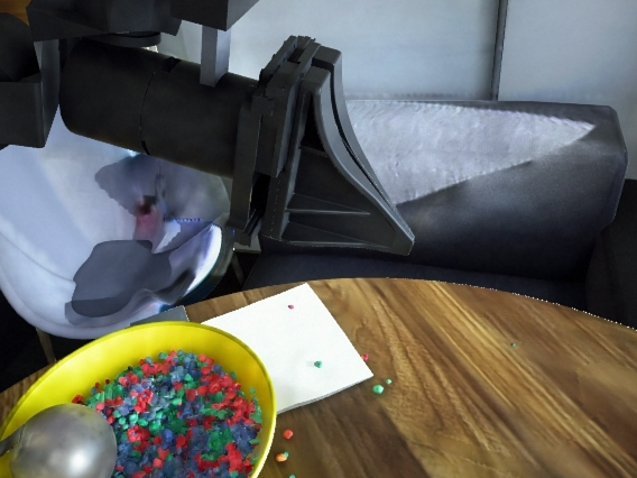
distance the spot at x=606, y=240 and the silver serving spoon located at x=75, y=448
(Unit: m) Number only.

1.30

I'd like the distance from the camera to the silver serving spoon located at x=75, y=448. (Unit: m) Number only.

0.33

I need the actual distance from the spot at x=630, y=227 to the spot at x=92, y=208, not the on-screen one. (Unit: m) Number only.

1.61

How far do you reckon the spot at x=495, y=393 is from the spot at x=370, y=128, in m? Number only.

1.10

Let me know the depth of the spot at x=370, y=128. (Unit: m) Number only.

1.45

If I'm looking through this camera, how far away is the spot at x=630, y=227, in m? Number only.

1.36

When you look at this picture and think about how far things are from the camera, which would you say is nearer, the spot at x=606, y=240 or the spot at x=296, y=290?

spot at x=296, y=290

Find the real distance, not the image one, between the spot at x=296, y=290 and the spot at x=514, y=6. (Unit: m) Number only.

1.31

